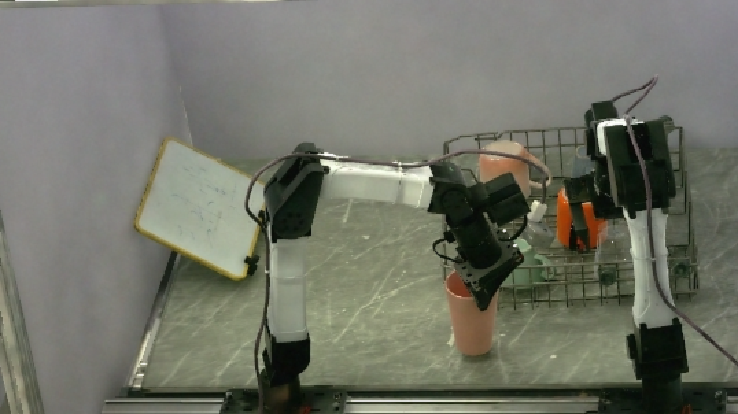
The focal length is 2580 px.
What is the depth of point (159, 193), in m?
4.508
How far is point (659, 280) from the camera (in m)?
3.956
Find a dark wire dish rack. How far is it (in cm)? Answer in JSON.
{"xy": [606, 270], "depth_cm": 426.3}
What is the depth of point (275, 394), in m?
4.099
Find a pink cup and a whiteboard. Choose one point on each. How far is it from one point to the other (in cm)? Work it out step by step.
Pink cup: at (467, 336), depth ≈ 419.6 cm
Whiteboard: at (187, 217), depth ≈ 449.8 cm
Offset in the image plane ≈ 52.3 cm
Depth offset = 449.8 - 419.6 = 30.2 cm
Total distance = sqrt(offset in the image plane^2 + depth offset^2) = sqrt(52.3^2 + 30.2^2) = 60.4 cm
